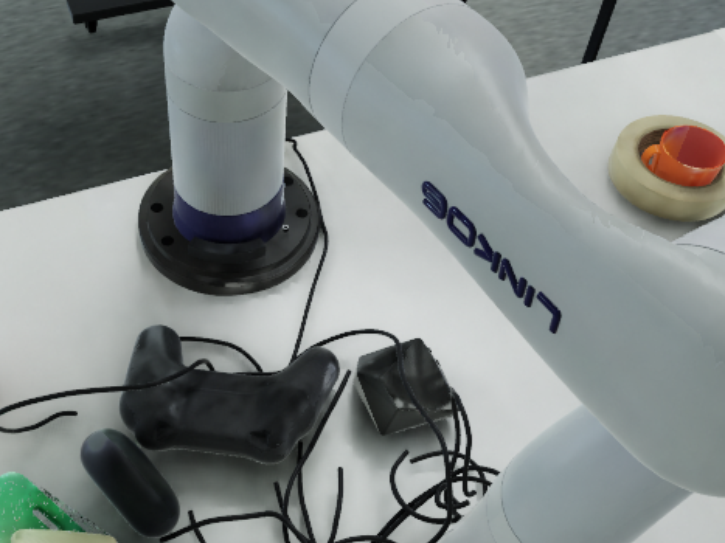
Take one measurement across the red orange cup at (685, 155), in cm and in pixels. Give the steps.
Physical size ≈ 5.7 cm
Edges: (661, 139), (715, 175)
Size in pixels = √((715 - 661)² + (175 - 139)²) = 65 px
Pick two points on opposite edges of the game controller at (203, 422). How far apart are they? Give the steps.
Physical size ≈ 14.1 cm
Edges: (133, 435), (327, 399)
Size in pixels = √((327 - 133)² + (435 - 399)²) = 197 px
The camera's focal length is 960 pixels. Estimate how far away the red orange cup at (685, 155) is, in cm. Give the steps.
Distance from the camera = focal length · physical size / size in pixels = 960 · 5.7 / 65 = 84.2 cm
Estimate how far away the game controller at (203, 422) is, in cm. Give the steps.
Distance from the camera = focal length · physical size / size in pixels = 960 · 14.1 / 197 = 68.7 cm
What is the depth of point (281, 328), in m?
0.78
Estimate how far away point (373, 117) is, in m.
0.44
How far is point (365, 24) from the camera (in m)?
0.45
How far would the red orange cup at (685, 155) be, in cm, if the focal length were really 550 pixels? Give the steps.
Distance from the camera = focal length · physical size / size in pixels = 550 · 5.7 / 65 = 48.2 cm
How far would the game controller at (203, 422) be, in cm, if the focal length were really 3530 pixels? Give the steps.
Distance from the camera = focal length · physical size / size in pixels = 3530 · 14.1 / 197 = 252.7 cm
